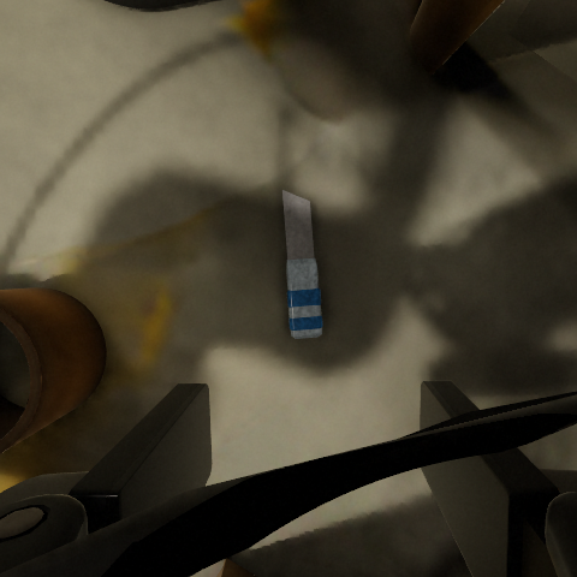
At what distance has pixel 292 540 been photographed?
252mm

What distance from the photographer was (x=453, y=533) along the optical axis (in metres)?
0.06

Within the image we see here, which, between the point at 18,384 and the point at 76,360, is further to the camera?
the point at 18,384

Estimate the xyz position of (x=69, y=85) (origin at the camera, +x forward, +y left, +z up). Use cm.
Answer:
(24.3, 14.4, 13.4)

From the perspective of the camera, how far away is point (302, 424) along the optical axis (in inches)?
9.76

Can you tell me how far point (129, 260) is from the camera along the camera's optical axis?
0.25m

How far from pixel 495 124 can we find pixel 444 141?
0.124 ft

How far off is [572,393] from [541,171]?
0.28 metres

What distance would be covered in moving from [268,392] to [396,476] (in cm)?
10.7

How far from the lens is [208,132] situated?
0.789ft

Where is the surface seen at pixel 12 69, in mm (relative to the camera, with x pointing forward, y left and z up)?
(244, 180, 144)

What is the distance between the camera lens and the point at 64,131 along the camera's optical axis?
9.64 inches

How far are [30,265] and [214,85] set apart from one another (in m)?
0.17

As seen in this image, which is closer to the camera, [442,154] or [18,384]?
[442,154]

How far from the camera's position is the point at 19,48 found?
24.3cm

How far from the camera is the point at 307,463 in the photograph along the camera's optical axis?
0.02m

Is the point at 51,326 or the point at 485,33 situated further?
the point at 485,33
